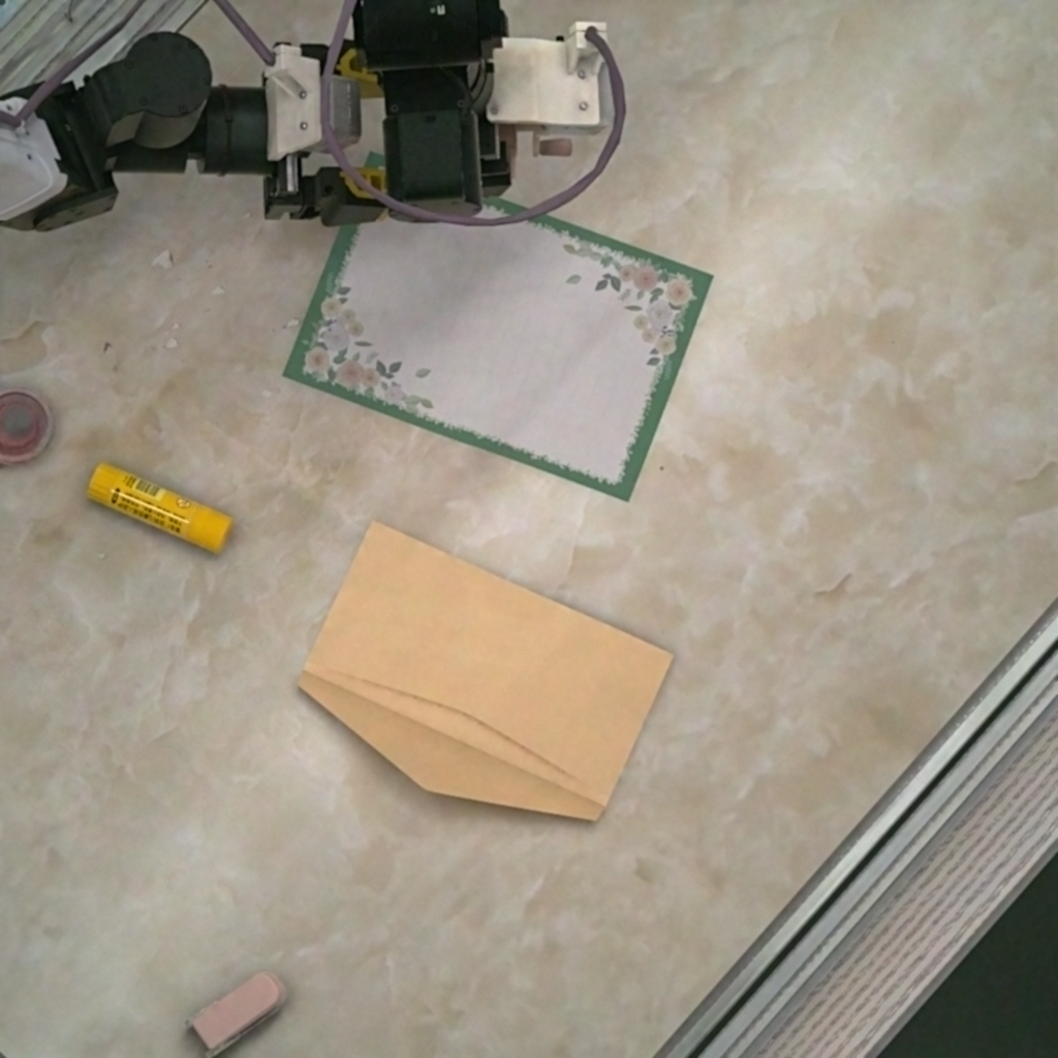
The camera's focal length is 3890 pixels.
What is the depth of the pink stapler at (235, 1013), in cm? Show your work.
Actual size ≈ 6.2 cm
Endpoints: (201, 1037), (281, 982)
Size in pixels = √((281 − 201)² + (1037 − 982)²) = 97 px
Distance = focal length × actual size / size in pixels = 3890 × 6.2 / 97 = 248.6 cm
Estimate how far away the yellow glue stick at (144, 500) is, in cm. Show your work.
Actual size ≈ 7.1 cm
Endpoints: (92, 478), (190, 520)
Size in pixels = √((190 − 92)² + (520 − 478)²) = 107 px
Distance = focal length × actual size / size in pixels = 3890 × 7.1 / 107 = 258.1 cm
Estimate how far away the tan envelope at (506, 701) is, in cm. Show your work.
Actual size ≈ 21.9 cm
Endpoints: (325, 621), (628, 756)
Size in pixels = √((628 − 325)² + (756 − 621)²) = 332 px
Distance = focal length × actual size / size in pixels = 3890 × 21.9 / 332 = 256.6 cm
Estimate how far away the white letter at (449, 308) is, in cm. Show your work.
Actual size ≈ 24.8 cm
Endpoints: (325, 263), (671, 389)
Size in pixels = √((671 − 325)² + (389 − 263)²) = 368 px
Distance = focal length × actual size / size in pixels = 3890 × 24.8 / 368 = 262.2 cm
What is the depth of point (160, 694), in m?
2.571
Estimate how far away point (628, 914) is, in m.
2.550
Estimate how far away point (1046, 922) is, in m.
3.329
